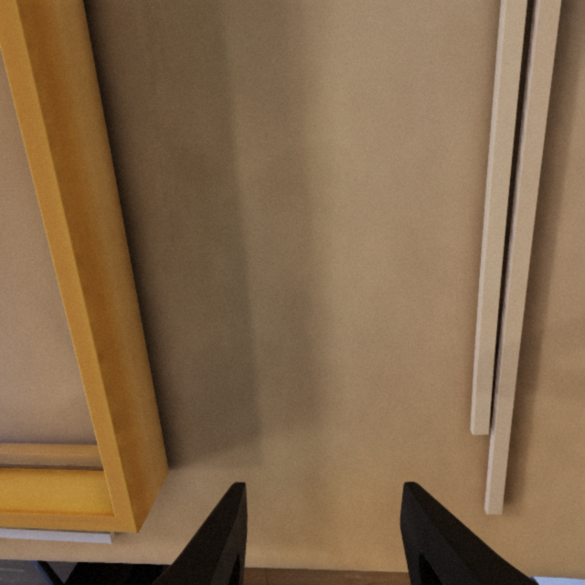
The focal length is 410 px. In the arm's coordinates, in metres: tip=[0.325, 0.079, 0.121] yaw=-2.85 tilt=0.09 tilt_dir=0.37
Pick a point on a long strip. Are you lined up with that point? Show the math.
Long strip: at (512, 324)
Spot straight below the gripper: (326, 384)
Error right in the picture ≈ 0.061 m
Error up in the picture ≈ 0.029 m
Picture right, in the arm's axes = (cos(yaw), sin(yaw)) = (cos(-2.85), sin(-2.85)) = (-0.958, -0.287)
Picture up, in the arm's axes = (-sin(yaw), cos(yaw)) = (0.287, -0.958)
Move = error right × picture right + error up × picture up = 0.061 × (-0.958, -0.287) + 0.029 × (0.287, -0.958) = (-0.050, -0.045) m
New position = tip + move = (0.325, 0.079) + (-0.050, -0.045) = (0.275, 0.034) m
Length of the move = √((-0.050)² + (-0.045)²) = 0.067 m
Lined up (within 0.02 m)? 0.067 ≥ 0.02, so no
